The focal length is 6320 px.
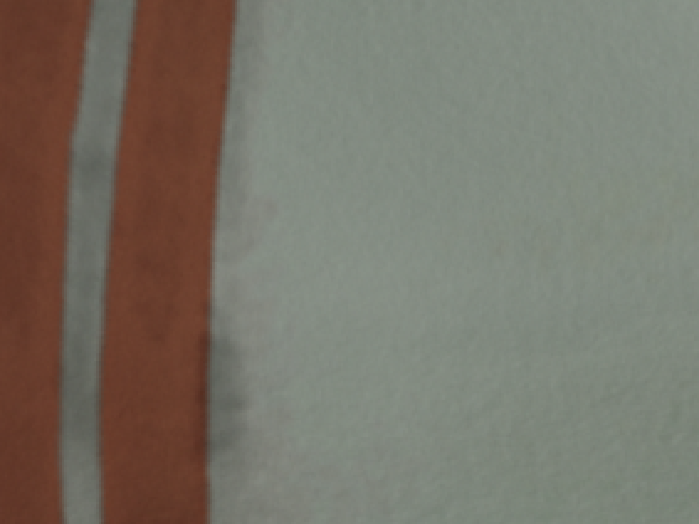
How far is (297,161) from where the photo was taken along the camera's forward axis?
602mm

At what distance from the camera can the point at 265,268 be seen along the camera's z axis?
60.0 centimetres

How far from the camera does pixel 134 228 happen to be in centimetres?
59.9

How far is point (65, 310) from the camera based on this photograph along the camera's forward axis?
0.597 m

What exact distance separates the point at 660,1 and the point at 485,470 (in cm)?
4.9

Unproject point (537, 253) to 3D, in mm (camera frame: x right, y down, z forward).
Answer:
(18, -1, 602)

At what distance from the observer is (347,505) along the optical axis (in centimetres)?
59.0

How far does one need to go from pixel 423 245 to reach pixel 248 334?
0.062ft

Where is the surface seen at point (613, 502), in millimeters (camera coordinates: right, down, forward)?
(25, 22, 589)

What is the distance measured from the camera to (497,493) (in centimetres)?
59.1

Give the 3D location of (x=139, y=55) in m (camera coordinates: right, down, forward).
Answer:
(-0.020, -0.020, 0.601)

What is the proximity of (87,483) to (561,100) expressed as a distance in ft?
0.193

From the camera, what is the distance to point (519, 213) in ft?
1.978

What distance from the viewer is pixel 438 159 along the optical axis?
0.603 metres

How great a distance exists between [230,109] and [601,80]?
1.40 inches

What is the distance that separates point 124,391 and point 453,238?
0.035 metres

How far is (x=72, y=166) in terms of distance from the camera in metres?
0.599

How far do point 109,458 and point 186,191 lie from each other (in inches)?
1.07
